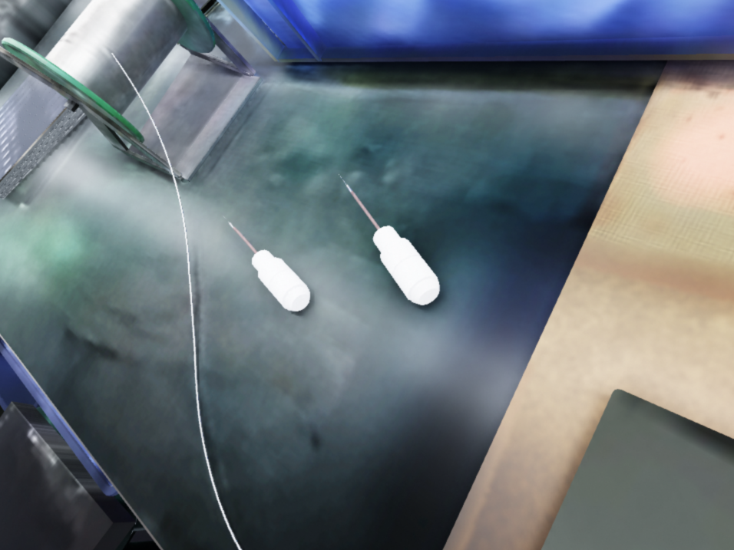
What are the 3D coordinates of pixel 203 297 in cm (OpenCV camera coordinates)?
(-8.0, 1.1, 22.0)

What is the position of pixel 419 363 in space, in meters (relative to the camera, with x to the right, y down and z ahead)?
(0.019, 0.032, 0.160)

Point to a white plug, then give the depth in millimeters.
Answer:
[427, 291], 159 millimeters

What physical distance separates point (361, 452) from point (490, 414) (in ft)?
0.15

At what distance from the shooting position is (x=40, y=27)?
495 millimetres

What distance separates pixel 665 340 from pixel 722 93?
0.09 m

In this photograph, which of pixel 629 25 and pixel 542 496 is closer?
pixel 542 496

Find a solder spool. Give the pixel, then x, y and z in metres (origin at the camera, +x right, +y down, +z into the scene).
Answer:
(118, 30), at (-0.130, -0.128, 0.235)

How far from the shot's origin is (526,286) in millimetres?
155

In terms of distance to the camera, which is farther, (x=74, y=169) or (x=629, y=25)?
(x=74, y=169)

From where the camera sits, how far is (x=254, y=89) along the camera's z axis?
27.3 cm

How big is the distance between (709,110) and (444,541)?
0.16 m

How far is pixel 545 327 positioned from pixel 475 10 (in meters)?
0.13

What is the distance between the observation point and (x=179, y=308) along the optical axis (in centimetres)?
22.4

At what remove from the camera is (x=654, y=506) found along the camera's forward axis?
0.351 feet

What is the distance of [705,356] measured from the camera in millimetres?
123

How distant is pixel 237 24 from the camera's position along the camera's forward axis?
319 millimetres

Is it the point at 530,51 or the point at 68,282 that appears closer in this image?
the point at 530,51

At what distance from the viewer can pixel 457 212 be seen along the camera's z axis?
7.03 inches
